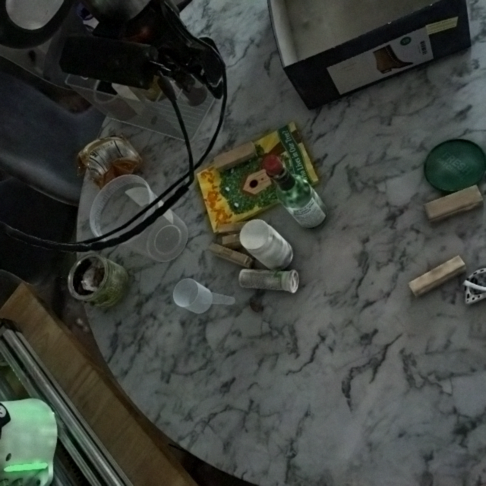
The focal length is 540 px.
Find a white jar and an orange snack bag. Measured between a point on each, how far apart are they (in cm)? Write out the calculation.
White jar: at (279, 247), depth: about 78.4 cm
Orange snack bag: at (115, 156), depth: about 101.6 cm
Difference in the image plane: about 33.9 cm
Depth difference = 101.6 - 78.4 = 23.2 cm
Straight-line distance = sqrt(difference in the image plane^2 + depth difference^2) = sqrt(33.9^2 + 23.2^2) = 41.1 cm
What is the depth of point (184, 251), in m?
0.927
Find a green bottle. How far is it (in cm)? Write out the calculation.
Location: (314, 209)
Opposite edges: (284, 205), (310, 185)
Size in the image = sqrt((310 - 284)^2 + (205 - 185)^2) = 33 px
True size: about 4.7 cm
Depth = focal length * true size / size in the image = 540 * 4.7 / 33 = 76.9 cm
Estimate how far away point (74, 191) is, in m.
1.454
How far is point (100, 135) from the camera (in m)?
1.129
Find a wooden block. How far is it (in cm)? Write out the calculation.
Location: (459, 206)
Opposite edges: (449, 194), (457, 214)
Size in the image = sqrt((457 - 449)^2 + (214 - 194)^2) = 22 px
True size: about 2.9 cm
Depth = focal length * true size / size in the image = 540 * 2.9 / 22 = 71.2 cm
